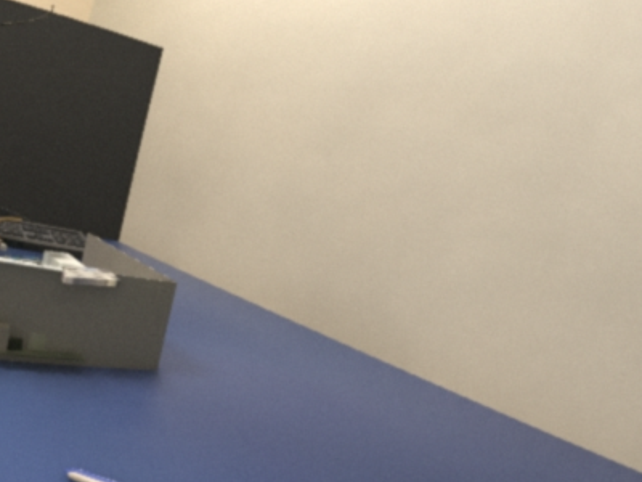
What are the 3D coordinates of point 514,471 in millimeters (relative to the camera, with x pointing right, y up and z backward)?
(198, -225, -590)

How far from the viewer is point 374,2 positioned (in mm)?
1050

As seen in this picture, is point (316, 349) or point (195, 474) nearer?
point (195, 474)

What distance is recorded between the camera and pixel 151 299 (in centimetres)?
60.3

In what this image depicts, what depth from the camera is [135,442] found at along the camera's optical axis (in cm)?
44.1

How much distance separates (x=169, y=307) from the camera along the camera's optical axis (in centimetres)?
61.8

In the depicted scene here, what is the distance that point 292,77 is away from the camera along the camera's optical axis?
1169 millimetres

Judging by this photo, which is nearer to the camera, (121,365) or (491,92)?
(121,365)

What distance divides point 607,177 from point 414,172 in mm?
304

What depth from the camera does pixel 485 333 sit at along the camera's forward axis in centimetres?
84.6

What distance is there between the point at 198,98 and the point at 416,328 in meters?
0.751

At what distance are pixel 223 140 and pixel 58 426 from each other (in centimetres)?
93.0

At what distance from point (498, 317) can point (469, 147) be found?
24.4cm

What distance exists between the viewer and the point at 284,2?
1.210m

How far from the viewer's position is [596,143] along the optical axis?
768mm

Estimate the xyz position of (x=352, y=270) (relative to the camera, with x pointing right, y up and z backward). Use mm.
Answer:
(50, -47, -1019)

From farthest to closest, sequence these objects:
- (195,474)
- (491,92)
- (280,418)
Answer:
(491,92)
(280,418)
(195,474)
